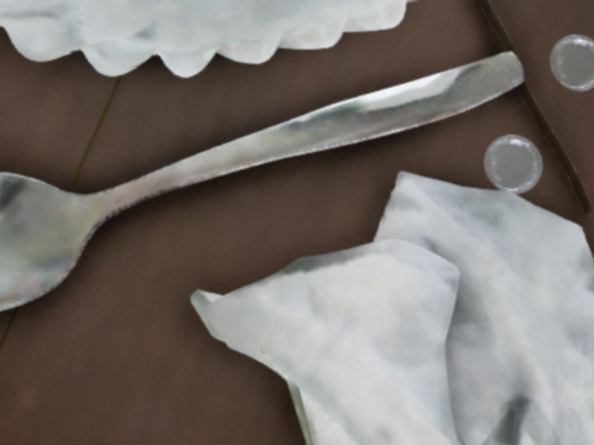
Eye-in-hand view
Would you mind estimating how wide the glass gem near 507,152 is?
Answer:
0.7 inches, roughly.
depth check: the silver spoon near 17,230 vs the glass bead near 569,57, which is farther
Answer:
I think the glass bead.
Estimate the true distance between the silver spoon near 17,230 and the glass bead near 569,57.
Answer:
Roughly 7.1 inches.
